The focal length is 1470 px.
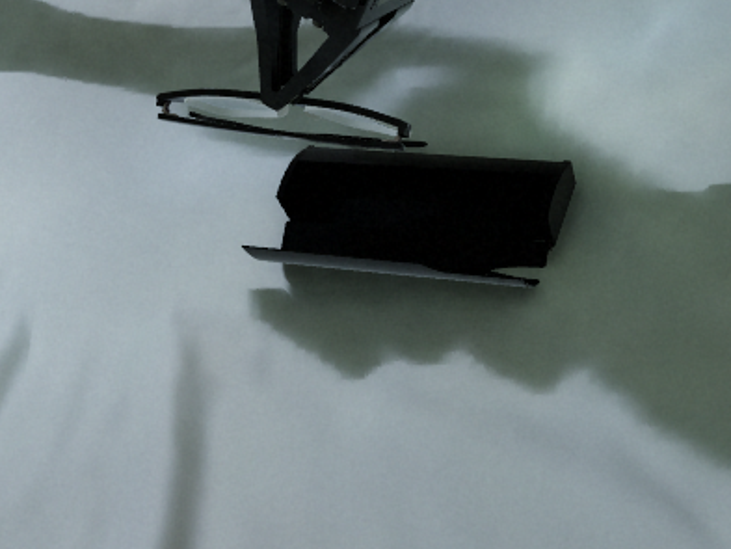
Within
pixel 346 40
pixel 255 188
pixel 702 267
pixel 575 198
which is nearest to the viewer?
pixel 346 40

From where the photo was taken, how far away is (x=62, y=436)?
78.8 centimetres

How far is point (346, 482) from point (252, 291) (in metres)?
0.155

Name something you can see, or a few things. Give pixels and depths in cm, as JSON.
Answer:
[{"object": "black glasses case", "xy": [491, 211], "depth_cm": 83.5}]

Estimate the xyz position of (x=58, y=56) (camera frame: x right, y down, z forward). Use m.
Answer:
(-0.220, -0.156, 1.046)

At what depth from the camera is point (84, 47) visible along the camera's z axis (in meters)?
1.046

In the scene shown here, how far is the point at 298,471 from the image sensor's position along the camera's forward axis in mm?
739

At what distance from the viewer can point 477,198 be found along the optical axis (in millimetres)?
844

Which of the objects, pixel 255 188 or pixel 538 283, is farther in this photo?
pixel 255 188

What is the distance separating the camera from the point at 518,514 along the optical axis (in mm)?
692

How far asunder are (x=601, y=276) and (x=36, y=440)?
1.034 feet

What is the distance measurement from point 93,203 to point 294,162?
0.147 m

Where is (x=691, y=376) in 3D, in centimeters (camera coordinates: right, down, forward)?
(15.8, 5.0, 72.4)

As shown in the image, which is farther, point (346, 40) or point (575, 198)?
point (575, 198)

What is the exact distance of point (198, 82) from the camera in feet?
3.233

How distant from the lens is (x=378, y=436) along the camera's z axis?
2.429 ft

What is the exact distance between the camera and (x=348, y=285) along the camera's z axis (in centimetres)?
82.3

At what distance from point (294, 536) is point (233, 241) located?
22.0cm
